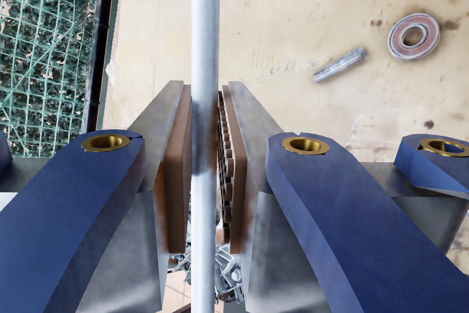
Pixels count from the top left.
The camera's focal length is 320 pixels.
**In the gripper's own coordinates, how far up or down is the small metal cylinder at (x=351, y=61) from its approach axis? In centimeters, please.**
down by 1.9

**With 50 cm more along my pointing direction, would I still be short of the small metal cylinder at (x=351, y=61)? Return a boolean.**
false

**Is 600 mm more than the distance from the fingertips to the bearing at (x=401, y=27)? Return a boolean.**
true

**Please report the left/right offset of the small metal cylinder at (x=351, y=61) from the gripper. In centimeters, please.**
right by 14.4

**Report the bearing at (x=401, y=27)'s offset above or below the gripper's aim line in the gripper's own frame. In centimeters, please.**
up by 1.2

